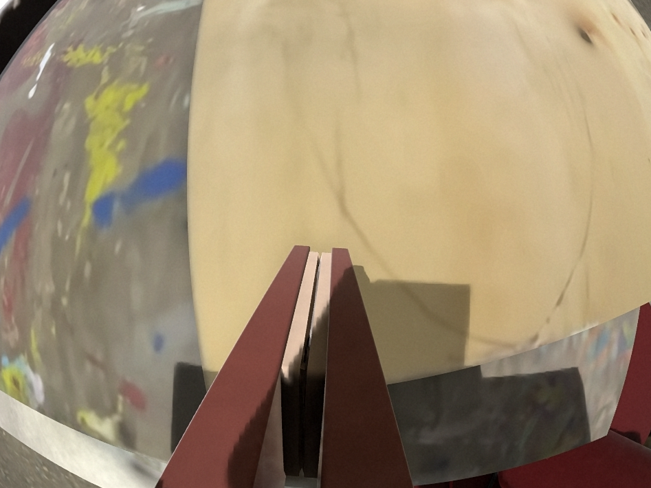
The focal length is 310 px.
Guess how far the point at (188, 202) is from the lens.

3.6 inches.

What's the spatial distance between the point at (298, 77) and the point at (234, 45)?

1.2 inches.

How far is the point at (298, 77) from where the picture was taken?

3.7 inches.

Checking: how far is the point at (234, 45) from my camera right now?

3.8 inches.

distance from camera to the point at (509, 256)?

3.5 inches.

